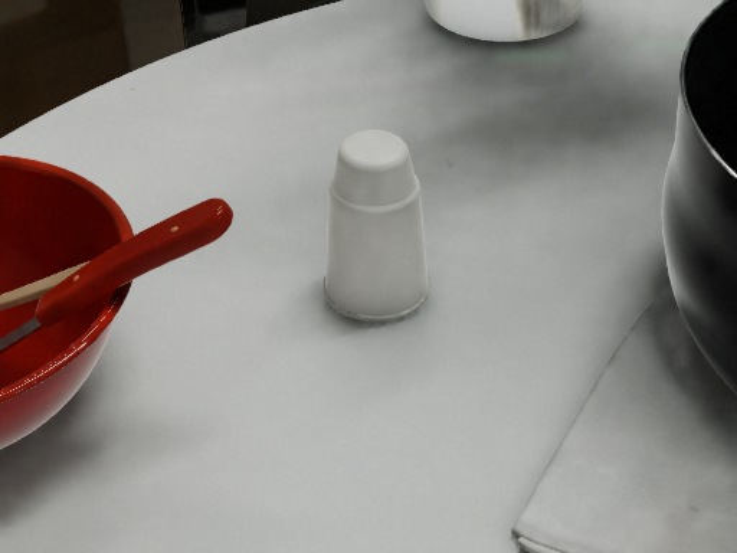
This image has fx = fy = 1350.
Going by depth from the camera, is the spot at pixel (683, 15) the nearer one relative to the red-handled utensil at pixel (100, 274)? No
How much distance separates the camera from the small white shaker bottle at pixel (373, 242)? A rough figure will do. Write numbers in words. Fifty-three centimetres
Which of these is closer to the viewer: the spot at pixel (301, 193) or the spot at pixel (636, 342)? The spot at pixel (636, 342)
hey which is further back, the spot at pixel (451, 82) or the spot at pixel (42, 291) The spot at pixel (451, 82)
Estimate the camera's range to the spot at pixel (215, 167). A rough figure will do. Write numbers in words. Sixty-four centimetres
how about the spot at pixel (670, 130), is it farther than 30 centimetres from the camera Yes
